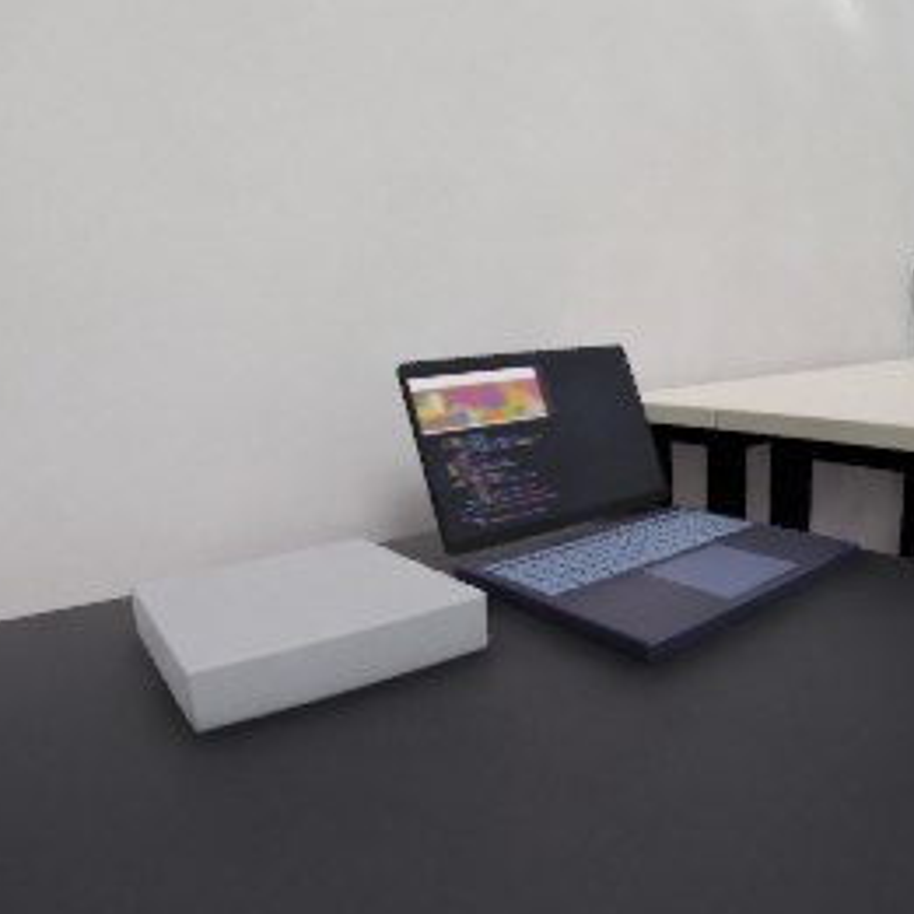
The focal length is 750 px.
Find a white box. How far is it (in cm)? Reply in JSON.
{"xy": [264, 649], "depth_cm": 45.2}
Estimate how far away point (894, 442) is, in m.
0.61
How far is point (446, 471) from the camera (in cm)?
70.3
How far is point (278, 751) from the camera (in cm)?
41.3
